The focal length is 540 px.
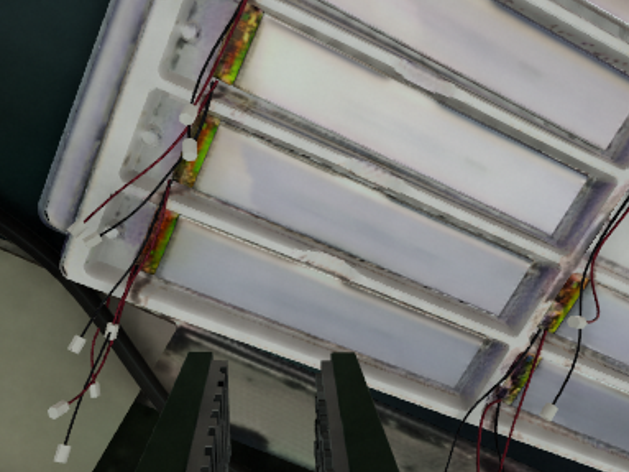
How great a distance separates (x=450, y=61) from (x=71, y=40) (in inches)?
4.73

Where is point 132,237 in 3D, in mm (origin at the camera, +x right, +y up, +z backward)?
(-62, 0, -178)

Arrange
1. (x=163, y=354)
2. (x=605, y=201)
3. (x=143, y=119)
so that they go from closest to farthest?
(x=143, y=119) → (x=605, y=201) → (x=163, y=354)

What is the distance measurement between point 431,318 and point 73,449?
15.3 cm

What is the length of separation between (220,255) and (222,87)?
0.054 metres

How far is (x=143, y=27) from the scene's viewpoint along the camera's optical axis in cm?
15.8

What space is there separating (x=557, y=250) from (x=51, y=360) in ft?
0.623

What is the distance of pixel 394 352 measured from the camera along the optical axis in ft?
0.653

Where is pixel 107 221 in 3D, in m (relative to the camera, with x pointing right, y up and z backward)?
(-0.068, 0.005, -0.172)

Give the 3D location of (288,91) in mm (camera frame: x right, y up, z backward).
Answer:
(-9, 44, -164)

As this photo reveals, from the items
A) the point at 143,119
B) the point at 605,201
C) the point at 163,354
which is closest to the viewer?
the point at 143,119

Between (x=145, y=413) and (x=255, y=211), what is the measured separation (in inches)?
4.61

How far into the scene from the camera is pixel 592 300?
0.201 meters

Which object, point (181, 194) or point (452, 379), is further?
point (452, 379)

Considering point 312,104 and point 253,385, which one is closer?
point 312,104

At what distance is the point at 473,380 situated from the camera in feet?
0.691

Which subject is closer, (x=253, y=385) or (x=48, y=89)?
(x=48, y=89)

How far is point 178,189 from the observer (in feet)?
0.571

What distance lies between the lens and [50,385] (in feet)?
0.674

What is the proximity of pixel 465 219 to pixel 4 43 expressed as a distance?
0.526 feet

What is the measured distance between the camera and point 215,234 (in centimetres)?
17.6

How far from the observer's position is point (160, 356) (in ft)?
0.676

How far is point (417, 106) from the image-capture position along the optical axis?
170 mm
